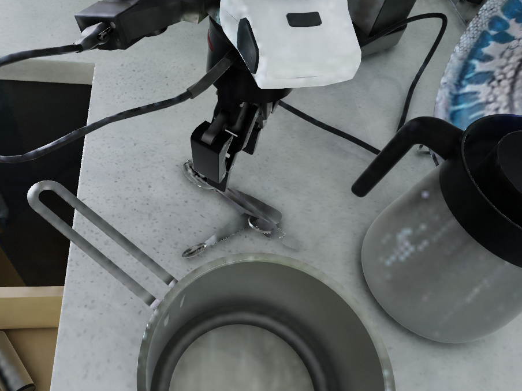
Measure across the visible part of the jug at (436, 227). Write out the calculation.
Physical size ≈ 20.4 cm
Edge pixels: (436, 117), (436, 340)
Apparent size = 340 − 117 = 223 px
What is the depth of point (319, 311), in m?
0.35
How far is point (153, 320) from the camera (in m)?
0.29
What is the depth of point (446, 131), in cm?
34.3
